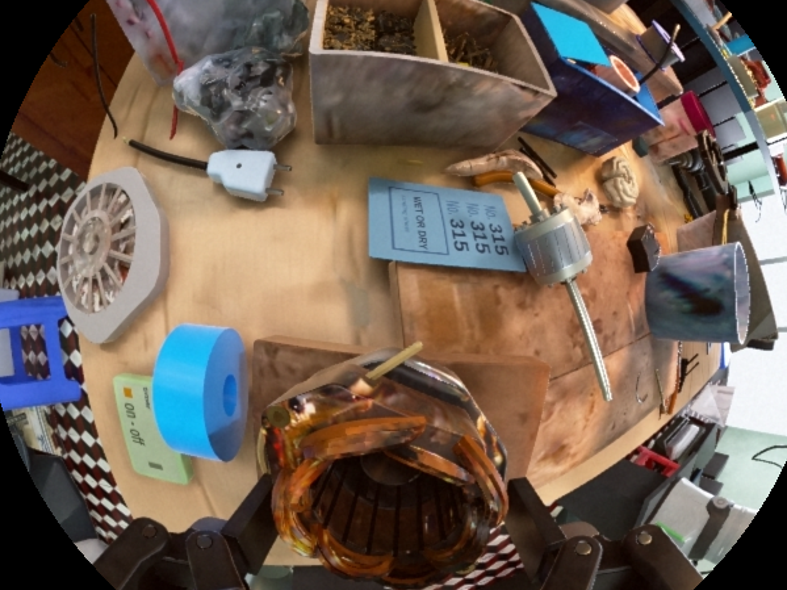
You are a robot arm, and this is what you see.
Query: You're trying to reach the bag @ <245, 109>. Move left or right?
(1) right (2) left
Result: 2
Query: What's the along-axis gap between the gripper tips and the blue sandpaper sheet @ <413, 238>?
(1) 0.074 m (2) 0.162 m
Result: 1
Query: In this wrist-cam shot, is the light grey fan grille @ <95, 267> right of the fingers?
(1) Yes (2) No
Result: 2
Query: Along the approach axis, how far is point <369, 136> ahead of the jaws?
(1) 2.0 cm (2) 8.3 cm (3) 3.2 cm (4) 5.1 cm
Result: 2
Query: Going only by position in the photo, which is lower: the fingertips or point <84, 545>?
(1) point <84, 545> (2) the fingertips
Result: 1
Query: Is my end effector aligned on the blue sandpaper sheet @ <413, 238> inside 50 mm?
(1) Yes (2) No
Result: 2
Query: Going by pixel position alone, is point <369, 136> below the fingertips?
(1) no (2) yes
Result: 1
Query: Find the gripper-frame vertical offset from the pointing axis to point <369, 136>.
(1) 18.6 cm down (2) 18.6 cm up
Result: 2
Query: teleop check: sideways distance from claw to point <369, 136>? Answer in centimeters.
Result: 2.0 cm to the left.
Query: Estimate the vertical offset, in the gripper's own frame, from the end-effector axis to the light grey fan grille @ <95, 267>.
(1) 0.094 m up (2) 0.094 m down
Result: 1
